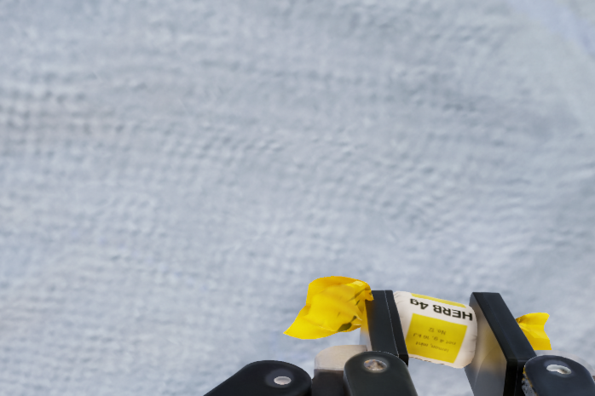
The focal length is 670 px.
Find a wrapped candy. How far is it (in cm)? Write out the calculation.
Pixel: (454, 335)
Edge pixels: (425, 360), (439, 299)
Size in the image = √((439 − 425)² + (360 − 299)²) = 63 px
Actual size ≈ 1.6 cm
Depth = focal length × actual size / size in the image = 670 × 1.6 / 63 = 17.0 cm
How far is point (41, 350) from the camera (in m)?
0.240
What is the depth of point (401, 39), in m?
0.197
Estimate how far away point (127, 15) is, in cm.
19.5
